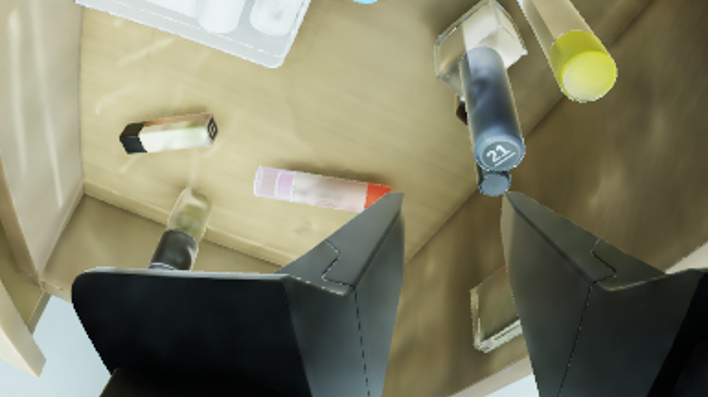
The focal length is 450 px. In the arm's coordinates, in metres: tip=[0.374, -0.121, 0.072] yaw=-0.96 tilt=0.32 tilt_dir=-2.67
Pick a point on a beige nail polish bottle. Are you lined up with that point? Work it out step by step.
Beige nail polish bottle: pixel (488, 15)
Spot straight below the gripper: (452, 78)
Error right in the image ≈ 0.013 m
Error up in the image ≈ 0.020 m
Image right, in the arm's axes = (cos(yaw), sin(yaw)) = (cos(-0.96), sin(-0.96)) = (0.574, -0.819)
Image up, in the arm's axes = (-sin(yaw), cos(yaw)) = (0.819, 0.574)
Move = error right · image right + error up · image up = 0.013 · (0.574, -0.819) + 0.020 · (0.819, 0.574) = (0.024, 0.001) m
Target = tip + move = (0.374, -0.121) + (0.024, 0.001) = (0.398, -0.120) m
Distance to move = √(0.024² + 0.001²) = 0.024 m
Lined up (within 0.02 m)? 0.024 ≥ 0.02, so no
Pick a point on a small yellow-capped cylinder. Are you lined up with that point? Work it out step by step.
Small yellow-capped cylinder: pixel (565, 30)
Spot straight below the gripper: (452, 78)
Error right in the image ≈ 0.030 m
Error up in the image ≈ 0.035 m
Image right, in the arm's axes = (cos(yaw), sin(yaw)) = (cos(-0.96), sin(-0.96)) = (0.574, -0.819)
Image up, in the arm's axes = (-sin(yaw), cos(yaw)) = (0.819, 0.574)
Move = error right · image right + error up · image up = 0.030 · (0.574, -0.819) + 0.035 · (0.819, 0.574) = (0.046, -0.004) m
Target = tip + move = (0.374, -0.121) + (0.046, -0.004) = (0.420, -0.125) m
Distance to move = √(0.046² + (-0.004)²) = 0.046 m
Lined up (within 0.02 m)? 0.046 ≥ 0.02, so no
